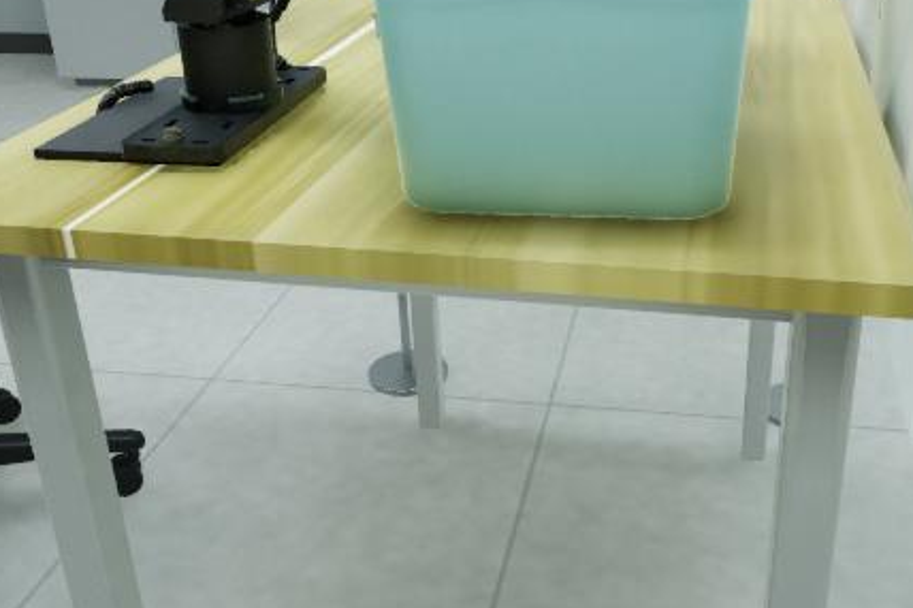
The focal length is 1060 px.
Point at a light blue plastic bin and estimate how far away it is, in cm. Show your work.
Location: (643, 11)
Edges: (379, 37), (748, 33)
Apparent size = √((748 - 379)² + (37 - 33)²) = 369 px
Actual size ≈ 18.7 cm
Depth = focal length · actual size / apparent size = 1060 · 18.7 / 369 = 53.7 cm
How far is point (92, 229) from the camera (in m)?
0.581
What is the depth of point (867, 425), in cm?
168.9
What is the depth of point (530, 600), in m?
1.348
